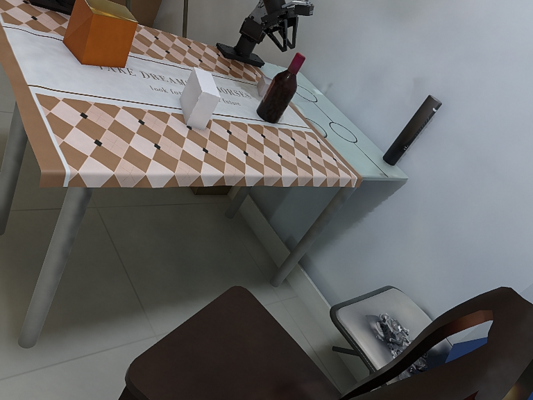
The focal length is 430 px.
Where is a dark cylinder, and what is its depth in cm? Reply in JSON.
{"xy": [429, 112], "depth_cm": 139.6}
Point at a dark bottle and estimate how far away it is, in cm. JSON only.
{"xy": [280, 86], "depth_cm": 118.7}
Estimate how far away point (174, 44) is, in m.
1.356
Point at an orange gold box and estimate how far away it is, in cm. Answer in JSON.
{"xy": [112, 37], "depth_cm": 97.2}
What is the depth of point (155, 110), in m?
0.978
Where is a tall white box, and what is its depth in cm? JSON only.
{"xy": [200, 110], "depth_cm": 97.6}
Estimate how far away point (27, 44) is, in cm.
89.7
